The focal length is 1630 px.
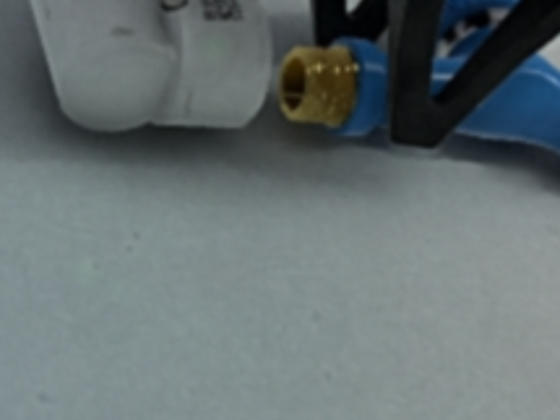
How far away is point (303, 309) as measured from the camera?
409mm

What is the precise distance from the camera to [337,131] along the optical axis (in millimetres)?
468

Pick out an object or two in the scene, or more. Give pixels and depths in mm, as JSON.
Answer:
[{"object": "pipe fitting", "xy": [170, 71], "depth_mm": 426}]

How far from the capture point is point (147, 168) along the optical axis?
43.4 cm

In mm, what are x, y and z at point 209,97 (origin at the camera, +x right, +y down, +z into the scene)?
(-19, -30, 432)

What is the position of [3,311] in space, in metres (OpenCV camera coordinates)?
(-0.064, 0.024, 0.372)

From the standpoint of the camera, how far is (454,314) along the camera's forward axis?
0.428 meters

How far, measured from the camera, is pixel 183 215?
423mm

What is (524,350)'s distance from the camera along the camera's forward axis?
0.425 metres

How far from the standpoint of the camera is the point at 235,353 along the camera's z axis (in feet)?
1.272

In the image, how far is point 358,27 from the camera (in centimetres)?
49.9
